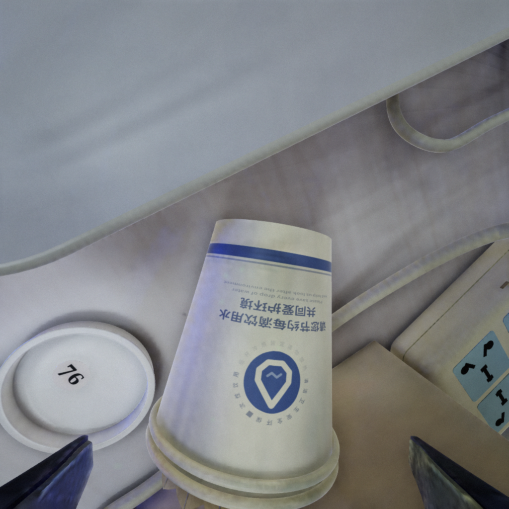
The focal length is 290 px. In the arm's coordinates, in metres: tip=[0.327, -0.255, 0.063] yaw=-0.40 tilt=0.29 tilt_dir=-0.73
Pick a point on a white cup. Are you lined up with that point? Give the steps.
White cup: pixel (266, 396)
Spot straight below the gripper: (240, 425)
Offset right in the picture ≈ 0.008 m
Offset up in the picture ≈ 0.008 m
Picture right, in the arm's axes = (cos(yaw), sin(yaw)) = (cos(-0.40), sin(-0.40)) = (0.921, -0.389)
Picture up, in the arm's axes = (-sin(yaw), cos(yaw)) = (0.389, 0.921)
Move = offset right × picture right + offset up × picture up = 0.008 × (0.921, -0.389) + 0.008 × (0.389, 0.921) = (0.010, 0.004) m
New position = tip + move = (0.327, -0.255) + (0.010, 0.004) = (0.337, -0.251) m
Distance to move = √(0.010² + 0.004²) = 0.011 m
Lined up (within 0.02 m)? 0.011 < 0.02, so yes
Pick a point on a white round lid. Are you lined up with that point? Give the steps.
White round lid: pixel (79, 394)
Spot straight below the gripper: (240, 425)
Offset right in the picture ≈ -0.066 m
Offset up in the picture ≈ -0.029 m (measured parallel to the ground, though from here the point appears above the landing spot)
Picture right, in the arm's axes = (cos(yaw), sin(yaw)) = (cos(-0.40), sin(-0.40)) = (0.921, -0.389)
Picture up, in the arm's axes = (-sin(yaw), cos(yaw)) = (0.389, 0.921)
Move = offset right × picture right + offset up × picture up = -0.066 × (0.921, -0.389) + (-0.029) × (0.389, 0.921) = (-0.072, -0.001) m
New position = tip + move = (0.327, -0.255) + (-0.072, -0.001) = (0.255, -0.256) m
Distance to move = √((-0.072)² + (-0.001)²) = 0.072 m
Lined up (within 0.02 m)? 0.072 ≥ 0.02, so no
